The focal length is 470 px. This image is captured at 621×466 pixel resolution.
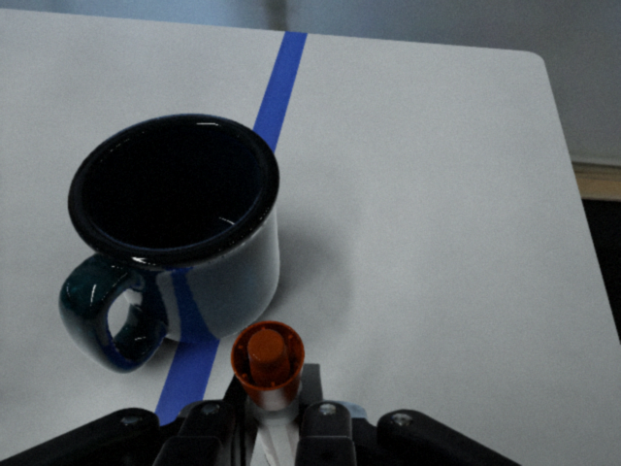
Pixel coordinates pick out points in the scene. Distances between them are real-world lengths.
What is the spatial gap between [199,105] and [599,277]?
0.340m

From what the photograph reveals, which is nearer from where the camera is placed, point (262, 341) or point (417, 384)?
point (262, 341)

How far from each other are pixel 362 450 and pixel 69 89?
43.6 centimetres

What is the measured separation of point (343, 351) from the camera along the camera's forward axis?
0.279 meters

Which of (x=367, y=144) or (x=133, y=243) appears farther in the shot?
(x=367, y=144)

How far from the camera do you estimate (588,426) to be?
253 millimetres

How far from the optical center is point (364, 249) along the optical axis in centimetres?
32.4

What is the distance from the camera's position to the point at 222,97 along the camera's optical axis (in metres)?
0.427

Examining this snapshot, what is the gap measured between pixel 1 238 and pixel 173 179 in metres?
0.141

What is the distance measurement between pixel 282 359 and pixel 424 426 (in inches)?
1.47

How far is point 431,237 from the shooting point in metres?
0.331

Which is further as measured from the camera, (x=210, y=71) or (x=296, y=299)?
(x=210, y=71)

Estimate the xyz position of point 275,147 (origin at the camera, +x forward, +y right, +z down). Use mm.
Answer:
(387, -29, -70)

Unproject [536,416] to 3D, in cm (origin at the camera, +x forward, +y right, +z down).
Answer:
(25.7, 12.3, 9.9)

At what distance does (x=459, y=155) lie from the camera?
38.2cm

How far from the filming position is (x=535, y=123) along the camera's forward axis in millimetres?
407

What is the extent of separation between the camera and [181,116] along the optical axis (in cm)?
26.4
